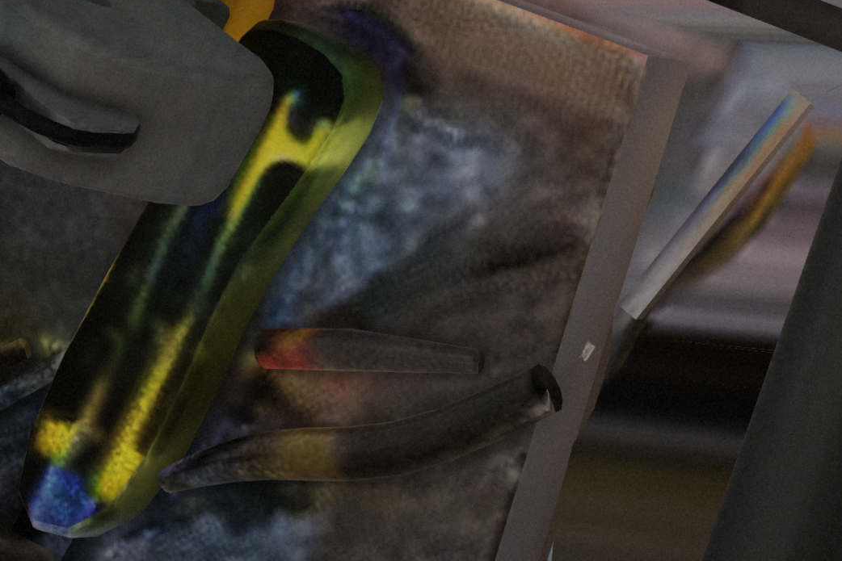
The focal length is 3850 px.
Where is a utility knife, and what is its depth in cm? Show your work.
Position in the image: (136, 426)
Opposite edges: (42, 546), (335, 33)
Size in the image = √((335 − 42)² + (546 − 33)²) = 591 px
True size ≈ 15.7 cm
Depth = focal length × true size / size in the image = 3850 × 15.7 / 591 = 102.3 cm
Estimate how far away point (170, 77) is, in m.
0.851
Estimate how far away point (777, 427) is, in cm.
80.4
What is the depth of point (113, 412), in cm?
98.3
